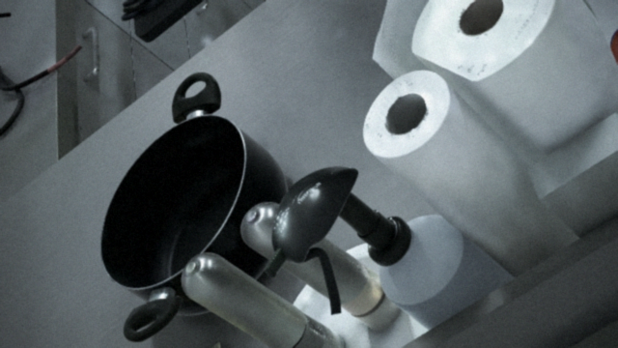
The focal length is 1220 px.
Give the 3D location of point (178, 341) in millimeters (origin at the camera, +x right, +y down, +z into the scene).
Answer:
(-161, 206, 1498)

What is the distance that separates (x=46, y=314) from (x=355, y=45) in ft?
1.906

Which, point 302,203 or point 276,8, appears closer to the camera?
point 302,203

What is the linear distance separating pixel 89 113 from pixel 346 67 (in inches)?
28.41

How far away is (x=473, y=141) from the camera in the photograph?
100.3cm

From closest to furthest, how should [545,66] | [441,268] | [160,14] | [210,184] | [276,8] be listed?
1. [545,66]
2. [441,268]
3. [210,184]
4. [276,8]
5. [160,14]

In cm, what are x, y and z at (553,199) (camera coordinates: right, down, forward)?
(20.5, 2.1, 101.7)

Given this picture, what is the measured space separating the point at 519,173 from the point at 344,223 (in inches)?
15.48

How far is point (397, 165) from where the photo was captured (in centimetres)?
100.3

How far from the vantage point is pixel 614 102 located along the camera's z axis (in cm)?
102.7

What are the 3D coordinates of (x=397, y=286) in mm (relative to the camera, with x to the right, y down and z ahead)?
(80, 102, 1100)

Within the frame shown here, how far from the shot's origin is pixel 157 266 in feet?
5.185

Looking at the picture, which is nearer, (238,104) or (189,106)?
(189,106)

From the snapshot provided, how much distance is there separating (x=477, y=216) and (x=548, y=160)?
7.7 cm

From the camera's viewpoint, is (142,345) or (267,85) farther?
(267,85)

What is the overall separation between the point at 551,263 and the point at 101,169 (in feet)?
3.033

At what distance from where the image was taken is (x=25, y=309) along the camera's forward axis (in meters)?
1.757

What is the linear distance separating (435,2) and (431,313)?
0.279 m

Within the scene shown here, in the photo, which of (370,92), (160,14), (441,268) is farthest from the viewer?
(160,14)

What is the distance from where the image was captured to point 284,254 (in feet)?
3.277

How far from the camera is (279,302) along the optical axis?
1.241 meters

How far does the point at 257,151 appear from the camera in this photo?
1.456 metres

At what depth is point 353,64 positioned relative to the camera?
5.098 ft
